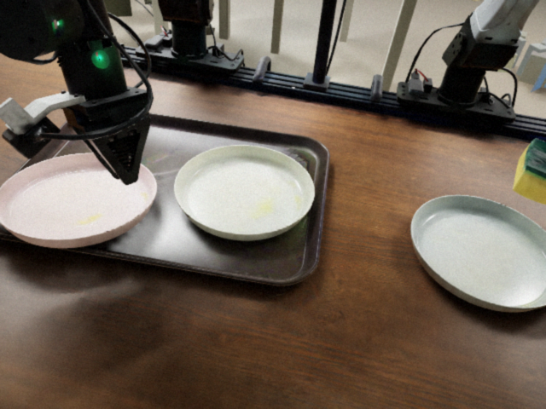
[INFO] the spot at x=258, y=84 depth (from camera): 82.1 cm
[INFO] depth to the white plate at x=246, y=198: 58.8 cm
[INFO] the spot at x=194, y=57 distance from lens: 81.6 cm
